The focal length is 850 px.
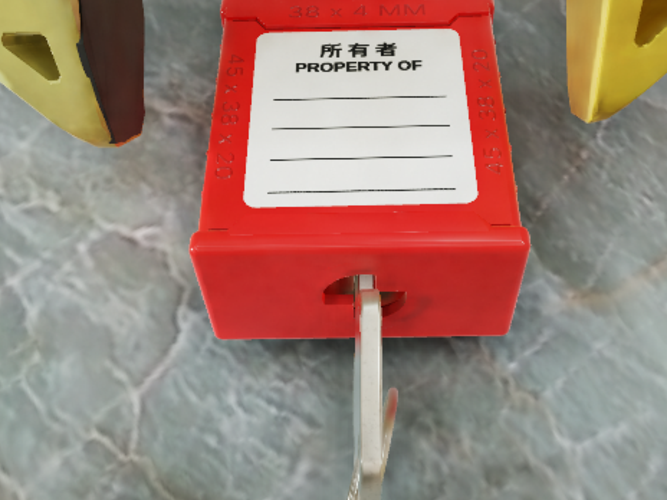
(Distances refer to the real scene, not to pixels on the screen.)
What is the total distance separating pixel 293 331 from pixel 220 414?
1.7 centimetres

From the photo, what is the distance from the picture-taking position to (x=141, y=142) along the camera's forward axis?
13.3 centimetres

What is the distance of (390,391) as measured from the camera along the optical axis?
0.315 feet

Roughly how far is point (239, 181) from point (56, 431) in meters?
0.04

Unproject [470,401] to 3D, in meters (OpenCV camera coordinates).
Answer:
(0.018, 0.020, 0.113)

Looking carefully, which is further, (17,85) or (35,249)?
(35,249)

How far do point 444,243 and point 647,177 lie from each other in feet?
0.16

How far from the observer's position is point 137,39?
112 mm

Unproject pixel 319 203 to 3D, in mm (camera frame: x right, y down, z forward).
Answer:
(-2, -5, 97)

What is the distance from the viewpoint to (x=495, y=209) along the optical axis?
0.314ft

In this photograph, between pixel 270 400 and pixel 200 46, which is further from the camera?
pixel 200 46

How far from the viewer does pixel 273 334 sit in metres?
0.11

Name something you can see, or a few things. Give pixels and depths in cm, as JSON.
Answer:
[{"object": "silver key", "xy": [367, 367], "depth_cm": 8.3}, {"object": "red padlock", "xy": [296, 150], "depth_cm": 10.2}]

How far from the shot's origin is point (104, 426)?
114 mm

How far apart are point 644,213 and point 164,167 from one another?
0.07 metres

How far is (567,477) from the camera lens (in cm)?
10.9

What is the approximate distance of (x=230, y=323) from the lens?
0.347 feet
